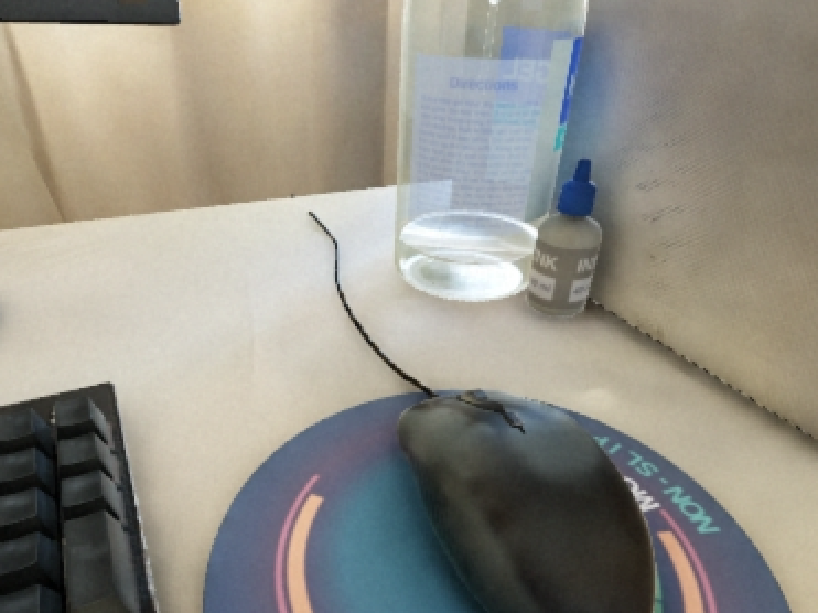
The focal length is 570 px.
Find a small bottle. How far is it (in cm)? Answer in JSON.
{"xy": [565, 296], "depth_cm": 33.6}
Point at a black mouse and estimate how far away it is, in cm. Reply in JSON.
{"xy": [530, 563], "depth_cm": 16.4}
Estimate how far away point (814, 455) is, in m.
0.25
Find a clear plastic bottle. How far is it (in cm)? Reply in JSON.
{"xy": [525, 38], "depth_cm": 27.3}
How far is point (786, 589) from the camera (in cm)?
19.3
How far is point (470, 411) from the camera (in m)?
0.21
